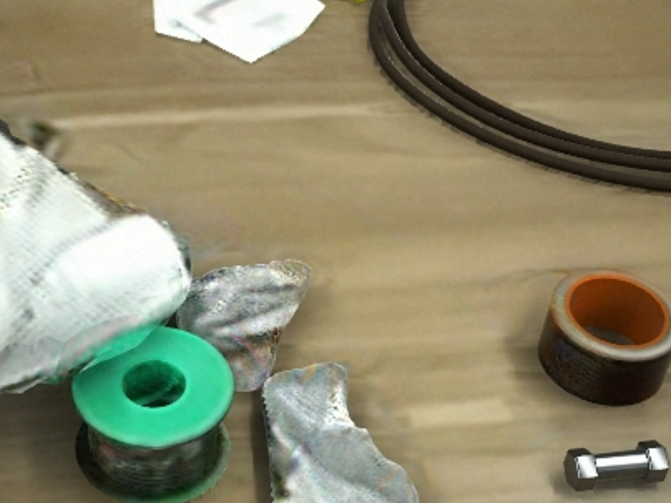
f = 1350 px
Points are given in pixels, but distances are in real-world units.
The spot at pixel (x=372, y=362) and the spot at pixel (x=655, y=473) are 10 cm apart.
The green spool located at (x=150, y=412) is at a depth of 40 cm.
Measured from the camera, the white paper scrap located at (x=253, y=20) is 62 cm away.
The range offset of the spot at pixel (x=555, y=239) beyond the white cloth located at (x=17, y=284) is 13 cm.
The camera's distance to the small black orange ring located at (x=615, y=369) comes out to 45 cm.
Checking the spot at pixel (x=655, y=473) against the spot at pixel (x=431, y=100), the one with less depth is the spot at pixel (x=655, y=473).
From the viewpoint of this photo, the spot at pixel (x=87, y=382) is 41 cm away.
